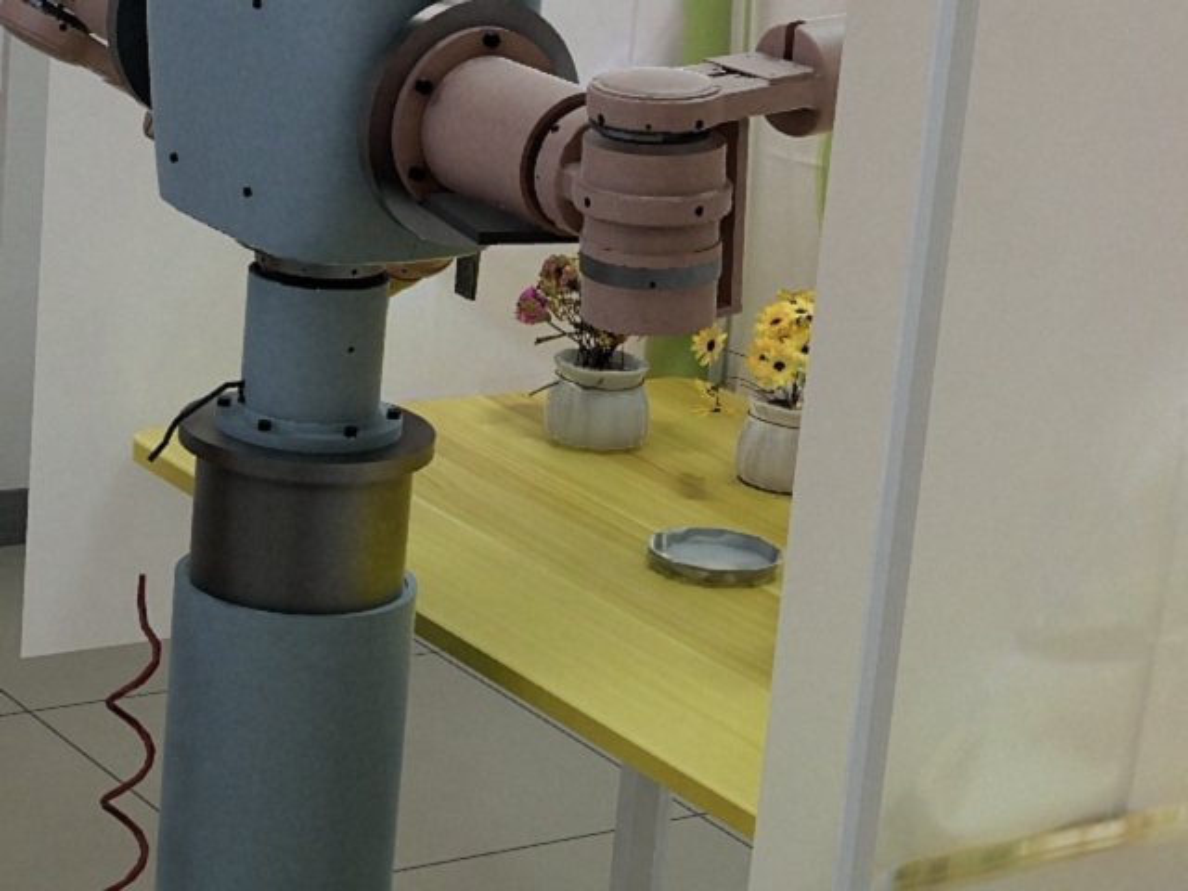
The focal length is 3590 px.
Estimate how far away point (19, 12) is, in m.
2.766
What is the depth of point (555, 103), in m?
2.245
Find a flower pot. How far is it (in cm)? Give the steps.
Location: (613, 411)
Edge pixels: (557, 256), (610, 448)
Size in the image = √((610 − 557)² + (448 − 256)²) = 199 px
Physical size ≈ 18.2 cm
Depth = focal length × physical size / size in the image = 3590 × 18.2 / 199 = 328.3 cm
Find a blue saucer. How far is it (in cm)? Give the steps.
Location: (730, 550)
Edge pixels: (648, 547), (781, 563)
Size in the image = √((781 − 648)² + (563 − 547)²) = 134 px
Physical size ≈ 10.8 cm
Depth = focal length × physical size / size in the image = 3590 × 10.8 / 134 = 289.3 cm
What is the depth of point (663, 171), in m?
2.159
